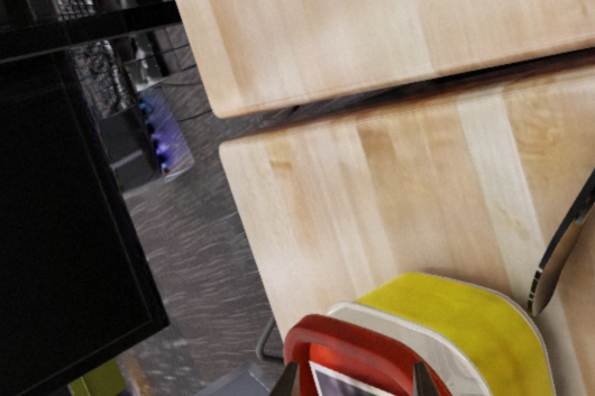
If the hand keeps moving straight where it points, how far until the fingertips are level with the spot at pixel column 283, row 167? Still 25.2 cm.
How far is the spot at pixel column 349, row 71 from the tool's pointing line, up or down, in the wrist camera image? I'd say 7.4 cm up.
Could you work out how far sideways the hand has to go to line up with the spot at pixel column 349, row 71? It comes to 0.9 cm to the left.
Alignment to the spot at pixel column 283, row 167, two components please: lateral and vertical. I'd say 5.8 cm to the left and 0.3 cm up.
